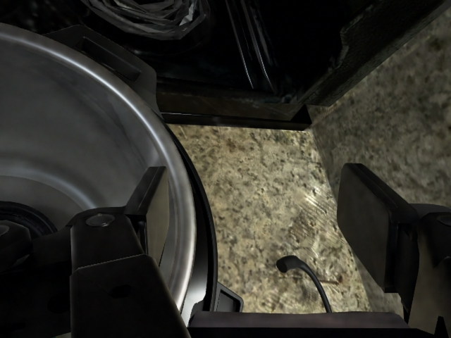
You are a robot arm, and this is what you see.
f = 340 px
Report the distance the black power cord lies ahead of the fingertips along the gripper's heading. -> Around 23.9 cm to go.
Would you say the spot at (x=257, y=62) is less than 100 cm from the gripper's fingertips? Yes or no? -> Yes.
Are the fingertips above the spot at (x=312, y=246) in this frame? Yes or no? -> Yes.
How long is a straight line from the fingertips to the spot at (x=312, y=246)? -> 38.6 cm.
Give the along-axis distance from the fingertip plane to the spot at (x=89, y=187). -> About 15.3 cm along the axis.
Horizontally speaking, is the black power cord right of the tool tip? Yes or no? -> Yes.
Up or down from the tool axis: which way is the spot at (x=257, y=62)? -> Go up.
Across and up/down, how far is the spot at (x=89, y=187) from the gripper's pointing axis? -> The gripper should go 12.3 cm to the left and 5.6 cm down.
